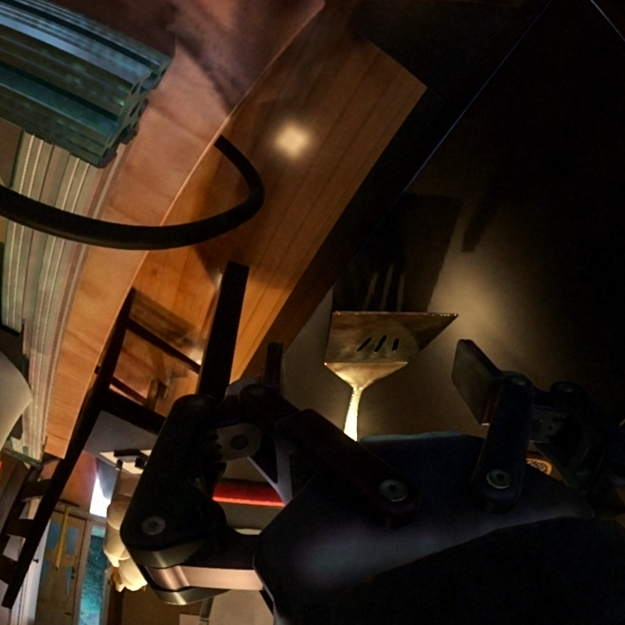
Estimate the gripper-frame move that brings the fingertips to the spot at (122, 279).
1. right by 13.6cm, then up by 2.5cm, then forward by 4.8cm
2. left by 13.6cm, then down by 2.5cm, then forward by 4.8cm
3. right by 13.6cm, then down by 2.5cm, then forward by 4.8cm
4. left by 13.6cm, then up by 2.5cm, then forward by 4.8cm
4.
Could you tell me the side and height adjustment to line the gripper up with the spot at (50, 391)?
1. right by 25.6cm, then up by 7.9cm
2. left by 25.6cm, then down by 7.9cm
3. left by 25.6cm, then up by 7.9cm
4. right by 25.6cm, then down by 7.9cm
2.
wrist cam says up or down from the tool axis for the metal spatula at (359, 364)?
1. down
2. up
1.
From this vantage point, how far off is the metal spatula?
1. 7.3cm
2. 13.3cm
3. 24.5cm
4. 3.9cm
3.
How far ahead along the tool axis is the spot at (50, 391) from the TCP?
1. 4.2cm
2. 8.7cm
2.
